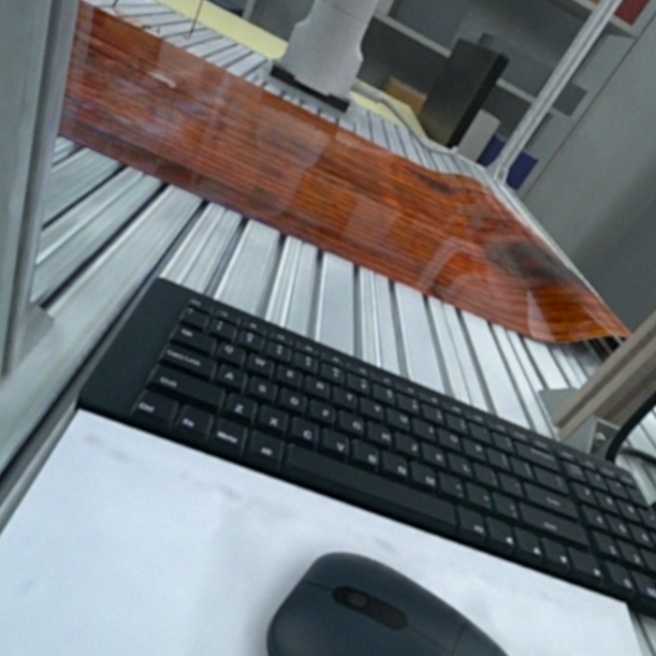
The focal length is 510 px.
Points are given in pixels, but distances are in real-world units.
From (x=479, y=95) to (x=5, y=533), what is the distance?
4.915ft

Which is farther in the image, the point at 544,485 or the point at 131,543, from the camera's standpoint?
the point at 544,485

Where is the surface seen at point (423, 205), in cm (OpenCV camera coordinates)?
(14.9, -19.2, 82.6)

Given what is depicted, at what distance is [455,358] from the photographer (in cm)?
45.9

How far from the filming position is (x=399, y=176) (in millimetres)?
912

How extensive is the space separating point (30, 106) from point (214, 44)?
1127mm

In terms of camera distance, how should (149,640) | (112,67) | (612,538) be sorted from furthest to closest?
(112,67), (612,538), (149,640)

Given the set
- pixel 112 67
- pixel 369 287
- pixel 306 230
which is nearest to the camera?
pixel 369 287

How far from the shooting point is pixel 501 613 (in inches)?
9.40

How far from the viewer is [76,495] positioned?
7.47 inches

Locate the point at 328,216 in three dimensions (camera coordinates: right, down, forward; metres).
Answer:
(-0.001, -0.127, 0.594)

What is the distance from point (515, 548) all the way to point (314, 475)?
0.390 feet

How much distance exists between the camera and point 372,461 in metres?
0.27

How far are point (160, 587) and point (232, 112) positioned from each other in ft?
2.35

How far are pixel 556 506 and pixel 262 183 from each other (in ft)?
1.44

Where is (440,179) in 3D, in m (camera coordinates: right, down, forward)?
(0.221, -0.291, 1.035)

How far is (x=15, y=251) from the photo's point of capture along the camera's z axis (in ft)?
0.62

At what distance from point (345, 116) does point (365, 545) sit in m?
1.02

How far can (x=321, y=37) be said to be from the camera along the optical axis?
1.00m

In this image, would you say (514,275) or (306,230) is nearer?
(306,230)

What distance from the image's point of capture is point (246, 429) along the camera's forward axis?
249 mm

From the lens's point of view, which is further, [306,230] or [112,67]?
[112,67]

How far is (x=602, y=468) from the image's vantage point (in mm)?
375
